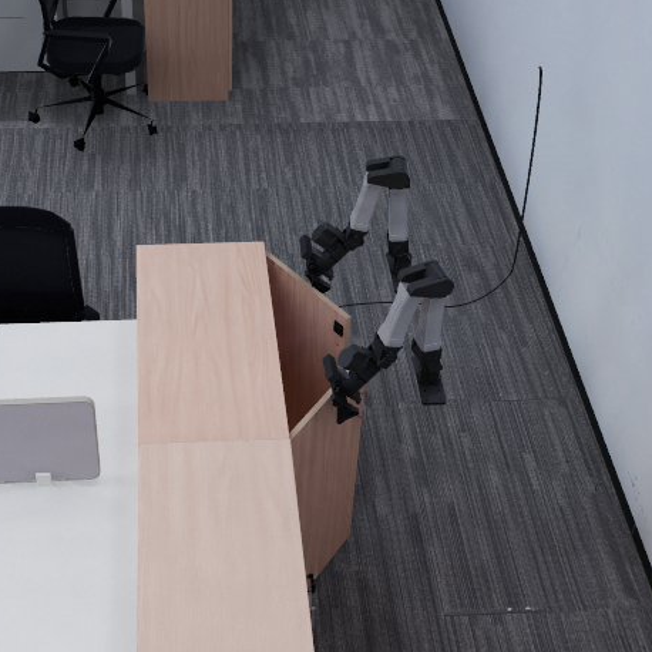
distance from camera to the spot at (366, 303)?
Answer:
Somewhere near 5.38 m.
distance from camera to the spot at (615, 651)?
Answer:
Somewhere near 4.12 m.
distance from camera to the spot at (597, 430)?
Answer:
Somewhere near 4.84 m.
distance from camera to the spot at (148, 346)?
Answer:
Somewhere near 3.78 m.
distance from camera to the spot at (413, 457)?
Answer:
Somewhere near 4.72 m.
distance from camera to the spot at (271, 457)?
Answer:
Somewhere near 3.46 m.
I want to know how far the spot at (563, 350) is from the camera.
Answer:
Estimated at 5.22 m.
